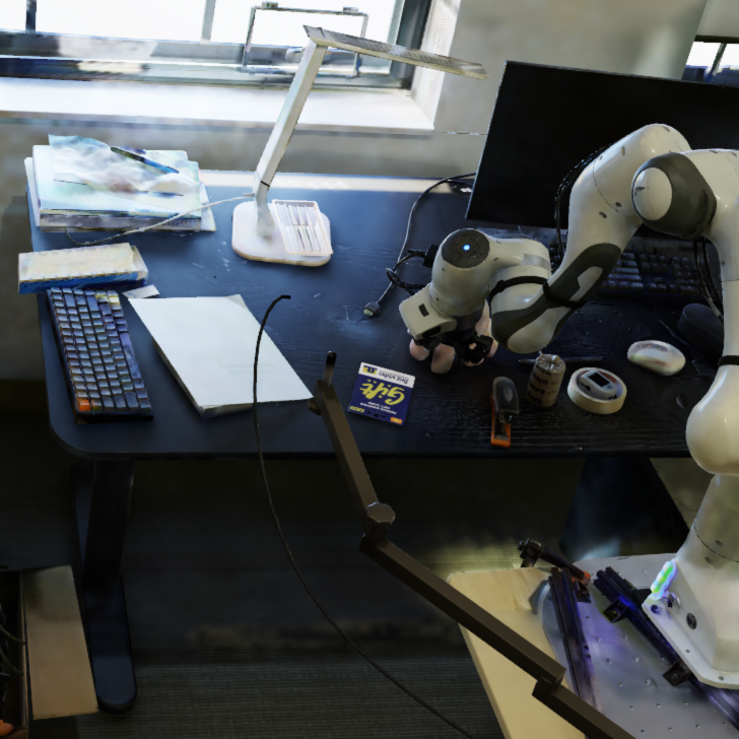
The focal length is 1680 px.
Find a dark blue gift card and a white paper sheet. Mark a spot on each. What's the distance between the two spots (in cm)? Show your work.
Dark blue gift card: at (378, 383), depth ~ 276.9 cm
White paper sheet: at (205, 325), depth ~ 279.3 cm
Offset in the image plane ~ 30.0 cm
Depth offset = 279.3 - 276.9 = 2.4 cm
Straight-line distance = sqrt(offset in the image plane**2 + depth offset**2) = sqrt(30.0**2 + 2.4**2) = 30.1 cm
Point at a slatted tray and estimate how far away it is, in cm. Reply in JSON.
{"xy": [325, 249], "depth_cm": 303.1}
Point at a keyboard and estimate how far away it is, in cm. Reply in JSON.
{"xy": [88, 325], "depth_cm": 273.5}
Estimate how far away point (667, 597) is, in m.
2.306
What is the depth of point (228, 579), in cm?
338.9
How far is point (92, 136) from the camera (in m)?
3.267
